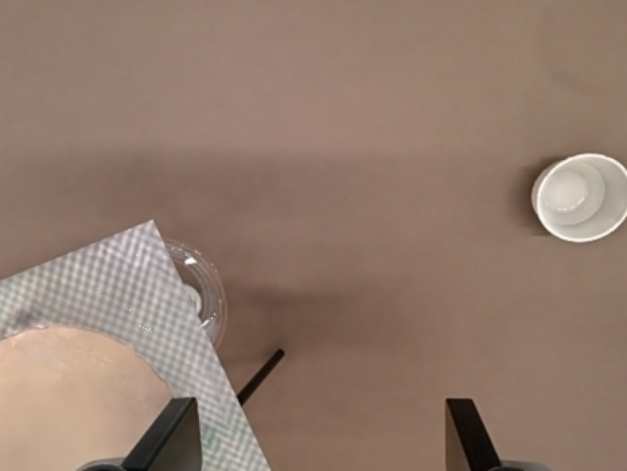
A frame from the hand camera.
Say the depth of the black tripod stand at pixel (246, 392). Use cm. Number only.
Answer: 26.4
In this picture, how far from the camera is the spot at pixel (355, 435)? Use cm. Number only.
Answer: 32.8
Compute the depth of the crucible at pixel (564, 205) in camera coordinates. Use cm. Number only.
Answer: 29.3
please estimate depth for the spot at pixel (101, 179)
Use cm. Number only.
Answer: 30.8
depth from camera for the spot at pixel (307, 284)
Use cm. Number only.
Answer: 31.2
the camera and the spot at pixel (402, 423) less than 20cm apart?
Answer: No.
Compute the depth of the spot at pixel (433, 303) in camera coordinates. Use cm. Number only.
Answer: 30.9
